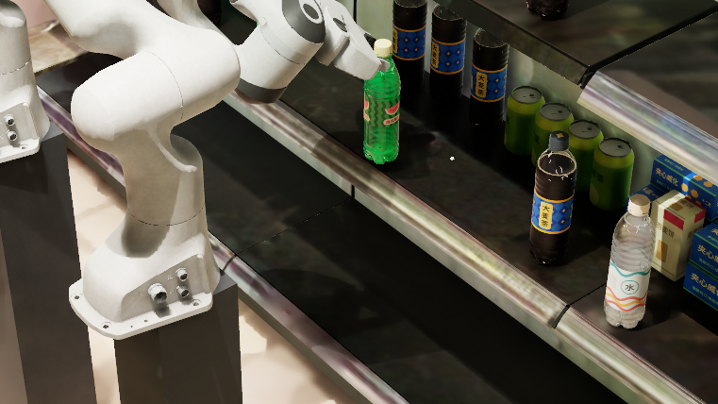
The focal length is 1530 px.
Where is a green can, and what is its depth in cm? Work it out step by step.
Location: (620, 155)
Opposite edges: (607, 210), (616, 137)
Size in the image = sqrt((616 - 607)**2 + (210 - 137)**2) = 74 px
Physical size ~ 12.3 cm
Distance = focal length * physical size / size in the image = 1530 * 12.3 / 74 = 254.3 cm
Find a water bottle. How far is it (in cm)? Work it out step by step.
Location: (628, 256)
Opposite edges: (610, 257), (651, 264)
Size in the image = sqrt((651 - 610)**2 + (264 - 257)**2) = 42 px
Physical size ~ 6.1 cm
Distance = focal length * physical size / size in the image = 1530 * 6.1 / 42 = 222.2 cm
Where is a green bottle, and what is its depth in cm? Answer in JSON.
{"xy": [379, 138], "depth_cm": 263.9}
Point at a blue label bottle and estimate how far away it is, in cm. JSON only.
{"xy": [492, 76], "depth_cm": 268.7}
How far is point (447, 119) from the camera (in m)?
2.798
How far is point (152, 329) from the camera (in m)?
2.214
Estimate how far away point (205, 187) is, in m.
3.345
